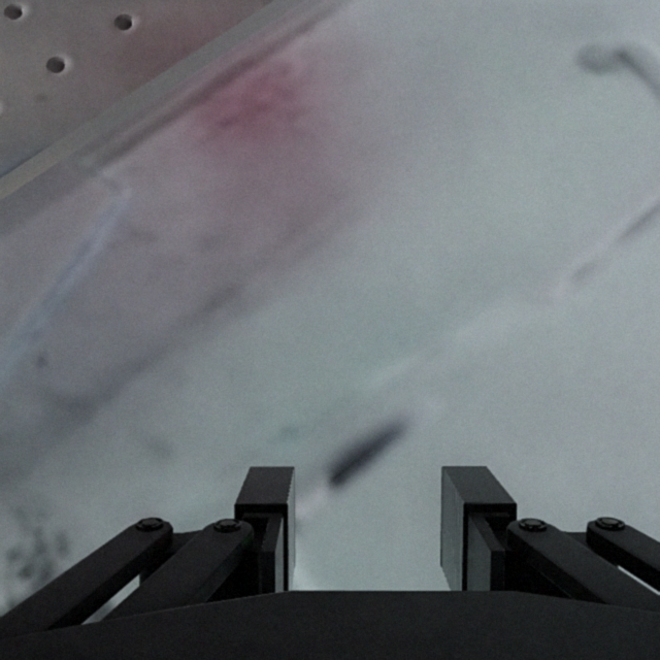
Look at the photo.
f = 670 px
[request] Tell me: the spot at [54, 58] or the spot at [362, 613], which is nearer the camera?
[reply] The spot at [362, 613].
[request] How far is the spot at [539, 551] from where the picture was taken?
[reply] ~8.2 cm.
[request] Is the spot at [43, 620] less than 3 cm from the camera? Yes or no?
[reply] No.
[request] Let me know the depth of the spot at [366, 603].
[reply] ~6.3 cm.
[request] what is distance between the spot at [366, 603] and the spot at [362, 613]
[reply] ~0.2 cm.
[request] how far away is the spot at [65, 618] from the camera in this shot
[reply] ~6.7 cm.
